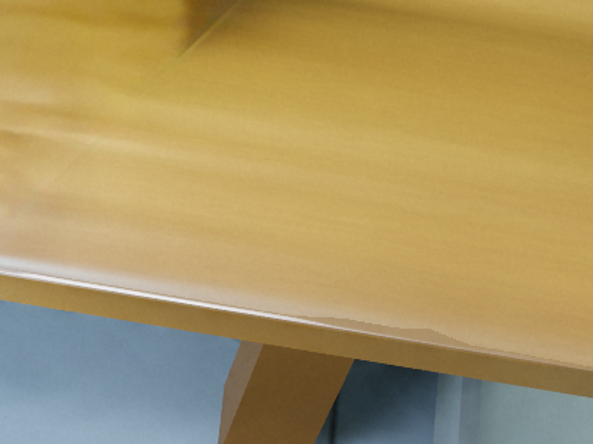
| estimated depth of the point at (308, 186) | 1.50m |
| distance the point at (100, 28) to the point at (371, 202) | 0.17m |
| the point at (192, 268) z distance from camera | 1.47m |
